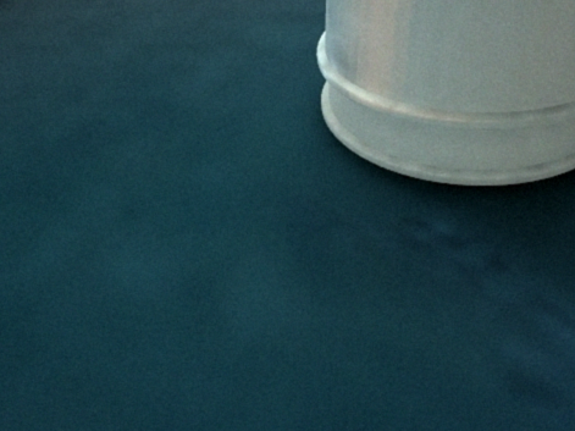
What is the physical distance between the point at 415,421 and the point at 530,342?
0.02 m

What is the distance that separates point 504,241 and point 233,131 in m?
0.07

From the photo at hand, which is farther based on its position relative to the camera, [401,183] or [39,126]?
[39,126]

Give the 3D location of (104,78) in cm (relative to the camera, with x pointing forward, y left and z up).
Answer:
(15.2, 6.1, 4.6)

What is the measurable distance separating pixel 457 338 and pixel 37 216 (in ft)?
0.30

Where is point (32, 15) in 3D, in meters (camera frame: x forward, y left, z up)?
(0.211, 0.119, 0.094)

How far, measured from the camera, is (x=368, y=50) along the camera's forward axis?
0.09m

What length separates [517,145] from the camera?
0.285 feet

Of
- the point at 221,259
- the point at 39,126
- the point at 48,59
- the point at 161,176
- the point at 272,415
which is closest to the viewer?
the point at 272,415

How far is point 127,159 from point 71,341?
51 mm

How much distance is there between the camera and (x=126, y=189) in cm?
10.7

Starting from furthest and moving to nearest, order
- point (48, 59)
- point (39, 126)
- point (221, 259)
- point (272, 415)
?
point (48, 59) → point (39, 126) → point (221, 259) → point (272, 415)

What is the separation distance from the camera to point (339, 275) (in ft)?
0.27

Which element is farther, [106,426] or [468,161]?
[468,161]

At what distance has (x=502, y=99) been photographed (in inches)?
3.13

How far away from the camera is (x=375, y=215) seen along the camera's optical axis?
91 millimetres

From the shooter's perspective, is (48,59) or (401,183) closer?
(401,183)

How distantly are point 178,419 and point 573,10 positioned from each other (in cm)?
8.8

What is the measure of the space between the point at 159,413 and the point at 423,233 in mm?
54

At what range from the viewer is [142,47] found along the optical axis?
0.17 meters

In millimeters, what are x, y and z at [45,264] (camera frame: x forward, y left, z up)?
(93, 48, -10)

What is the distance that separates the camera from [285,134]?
0.377 ft

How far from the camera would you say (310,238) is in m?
0.09
